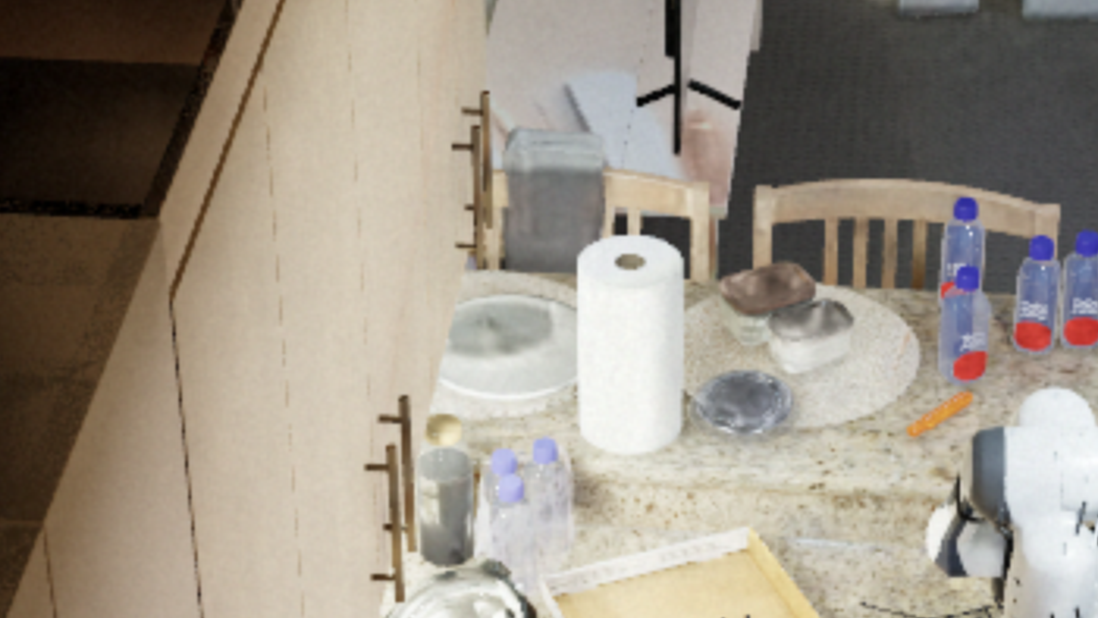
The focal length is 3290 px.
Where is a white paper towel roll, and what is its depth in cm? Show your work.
Location: (619, 387)
Opposite edges: (630, 235), (630, 454)
Size in the image = 454 - 235 = 219 px
Physical size ≈ 31.6 cm
Depth = focal length * physical size / size in the image = 3290 * 31.6 / 219 = 474.7 cm
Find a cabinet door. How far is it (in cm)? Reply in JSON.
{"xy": [403, 412], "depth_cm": 359.7}
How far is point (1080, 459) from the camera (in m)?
3.729
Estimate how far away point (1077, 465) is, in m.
3.727
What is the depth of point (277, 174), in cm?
295.6
